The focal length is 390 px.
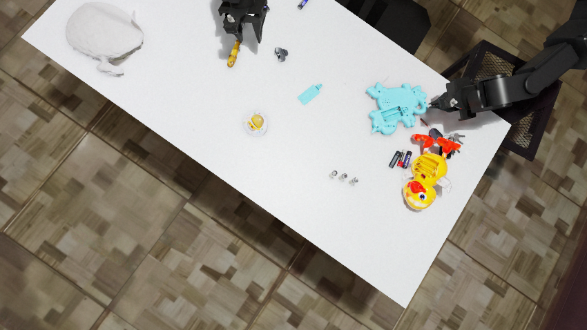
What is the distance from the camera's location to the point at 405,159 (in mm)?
1046

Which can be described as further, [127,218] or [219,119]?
[127,218]

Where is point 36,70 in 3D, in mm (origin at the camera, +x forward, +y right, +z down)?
(1894, -1240, -459)

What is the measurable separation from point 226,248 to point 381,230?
1.032 metres

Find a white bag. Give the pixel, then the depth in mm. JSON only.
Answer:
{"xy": [109, 36], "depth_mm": 976}

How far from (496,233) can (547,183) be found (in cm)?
40.5

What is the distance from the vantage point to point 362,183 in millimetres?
1035

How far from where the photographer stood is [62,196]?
5.996 feet

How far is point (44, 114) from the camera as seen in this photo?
6.132 ft

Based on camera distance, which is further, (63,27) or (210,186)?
(210,186)

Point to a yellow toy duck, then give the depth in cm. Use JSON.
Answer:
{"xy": [434, 175], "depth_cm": 97.5}

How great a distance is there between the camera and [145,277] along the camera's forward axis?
5.957 ft

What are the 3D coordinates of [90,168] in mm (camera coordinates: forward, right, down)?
(1857, -953, 13)

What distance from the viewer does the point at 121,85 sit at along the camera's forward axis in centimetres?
100.7

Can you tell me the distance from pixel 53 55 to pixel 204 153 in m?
0.458

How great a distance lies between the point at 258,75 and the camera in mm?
1047

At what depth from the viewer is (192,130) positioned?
1.009 metres

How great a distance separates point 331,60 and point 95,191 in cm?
135.0

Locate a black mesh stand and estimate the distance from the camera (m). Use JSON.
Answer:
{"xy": [476, 59], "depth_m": 1.441}

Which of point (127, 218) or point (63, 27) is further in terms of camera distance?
point (127, 218)

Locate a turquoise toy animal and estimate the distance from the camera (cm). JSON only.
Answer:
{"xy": [393, 101], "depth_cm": 104.8}
